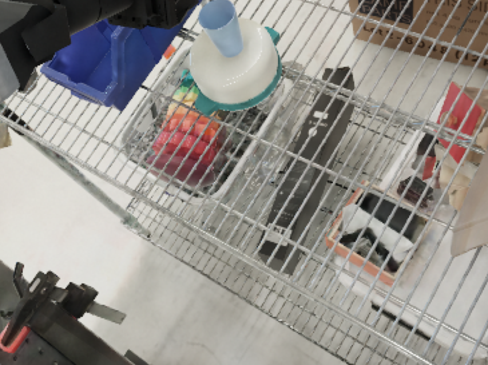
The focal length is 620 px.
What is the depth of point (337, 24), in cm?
174.7
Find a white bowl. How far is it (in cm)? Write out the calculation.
Pixel: (218, 87)
Opposite edges: (190, 71), (280, 59)
Apparent size = sqrt((280 - 190)^2 + (71 - 59)^2) = 91 px
True size ≈ 12.7 cm
Distance = focal length * true size / apparent size = 620 * 12.7 / 91 = 86.5 cm
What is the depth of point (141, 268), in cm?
160.5
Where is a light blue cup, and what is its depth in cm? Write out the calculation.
Pixel: (226, 39)
Opposite edges: (210, 1), (236, 54)
Apparent size = sqrt((236 - 210)^2 + (54 - 1)^2) = 59 px
True size ≈ 8.0 cm
Distance = focal length * true size / apparent size = 620 * 8.0 / 59 = 84.1 cm
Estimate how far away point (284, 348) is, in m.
1.402
